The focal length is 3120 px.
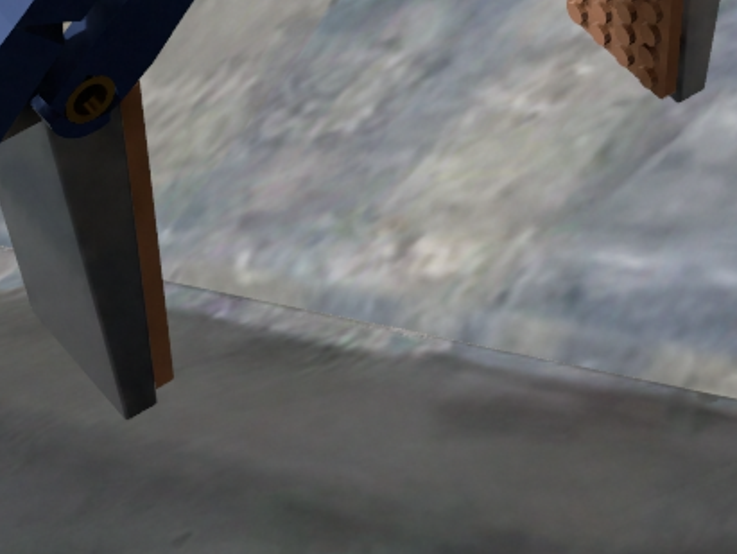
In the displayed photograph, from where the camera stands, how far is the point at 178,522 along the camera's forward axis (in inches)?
19.65

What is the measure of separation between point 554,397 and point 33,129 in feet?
0.72

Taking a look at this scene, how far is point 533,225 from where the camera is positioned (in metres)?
0.60

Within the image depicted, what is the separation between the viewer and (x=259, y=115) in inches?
25.41

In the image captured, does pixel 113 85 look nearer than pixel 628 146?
Yes

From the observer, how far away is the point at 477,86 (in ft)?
2.09

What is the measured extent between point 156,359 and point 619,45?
0.253ft

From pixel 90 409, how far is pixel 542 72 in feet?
0.48

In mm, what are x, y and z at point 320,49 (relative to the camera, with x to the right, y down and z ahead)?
(-10, -48, 657)

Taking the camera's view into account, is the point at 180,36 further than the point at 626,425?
Yes

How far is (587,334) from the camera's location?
22.75 inches

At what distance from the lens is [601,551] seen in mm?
477

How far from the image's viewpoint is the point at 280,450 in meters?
0.51

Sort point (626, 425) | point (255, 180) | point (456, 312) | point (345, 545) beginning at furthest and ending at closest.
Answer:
point (255, 180), point (456, 312), point (626, 425), point (345, 545)

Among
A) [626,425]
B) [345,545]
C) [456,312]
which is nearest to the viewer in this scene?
[345,545]

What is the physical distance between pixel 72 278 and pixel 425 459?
16.5cm

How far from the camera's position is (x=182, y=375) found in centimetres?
54.8

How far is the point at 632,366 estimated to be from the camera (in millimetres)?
569

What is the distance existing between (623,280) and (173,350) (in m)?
0.09

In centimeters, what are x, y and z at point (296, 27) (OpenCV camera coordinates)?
(-1.5, -5.3, 66.4)

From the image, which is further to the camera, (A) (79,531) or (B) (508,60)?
(B) (508,60)

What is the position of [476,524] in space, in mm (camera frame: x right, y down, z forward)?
(17, 39, 487)

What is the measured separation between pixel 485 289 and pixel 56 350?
0.281ft
